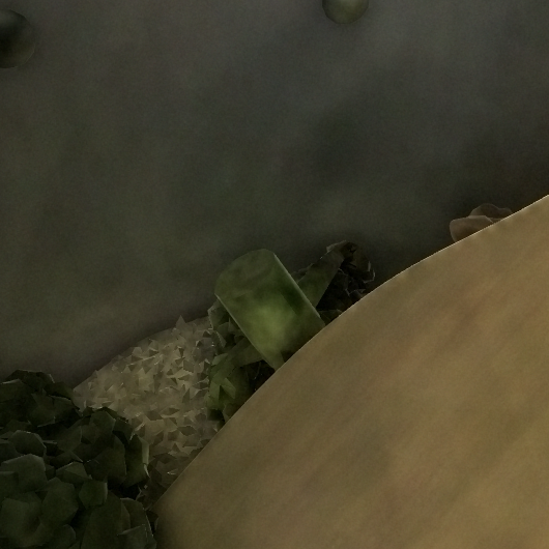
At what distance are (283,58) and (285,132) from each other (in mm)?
18

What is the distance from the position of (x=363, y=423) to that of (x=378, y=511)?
13 millimetres

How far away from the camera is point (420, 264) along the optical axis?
9.3 centimetres

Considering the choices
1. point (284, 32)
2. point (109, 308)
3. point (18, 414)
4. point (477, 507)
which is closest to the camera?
point (477, 507)

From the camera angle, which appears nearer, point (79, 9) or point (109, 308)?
point (79, 9)

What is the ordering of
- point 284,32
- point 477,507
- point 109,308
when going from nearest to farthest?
point 477,507 → point 284,32 → point 109,308

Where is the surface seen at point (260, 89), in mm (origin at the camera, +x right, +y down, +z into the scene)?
(-3, -42, 138)

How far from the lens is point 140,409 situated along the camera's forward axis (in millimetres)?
140

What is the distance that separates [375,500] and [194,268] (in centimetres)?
9.3

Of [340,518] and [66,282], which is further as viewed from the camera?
[66,282]

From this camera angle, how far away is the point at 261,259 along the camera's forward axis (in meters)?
0.111

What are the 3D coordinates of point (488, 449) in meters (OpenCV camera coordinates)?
(0.029, 0.024, 0.078)

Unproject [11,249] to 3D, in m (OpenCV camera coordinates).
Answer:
(-0.055, -0.005, 0.128)

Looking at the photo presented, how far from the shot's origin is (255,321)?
0.108 meters

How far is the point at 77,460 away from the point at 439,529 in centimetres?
6.0

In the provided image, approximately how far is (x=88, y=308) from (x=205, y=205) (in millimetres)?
39

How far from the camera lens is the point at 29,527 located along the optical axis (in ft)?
0.281

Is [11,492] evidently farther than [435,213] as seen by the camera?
No

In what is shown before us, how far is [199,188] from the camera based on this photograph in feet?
0.490

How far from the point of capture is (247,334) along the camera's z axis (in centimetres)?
11.3

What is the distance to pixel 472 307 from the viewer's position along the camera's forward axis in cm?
8.6

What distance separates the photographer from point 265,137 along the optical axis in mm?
146

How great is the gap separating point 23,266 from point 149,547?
0.070 m
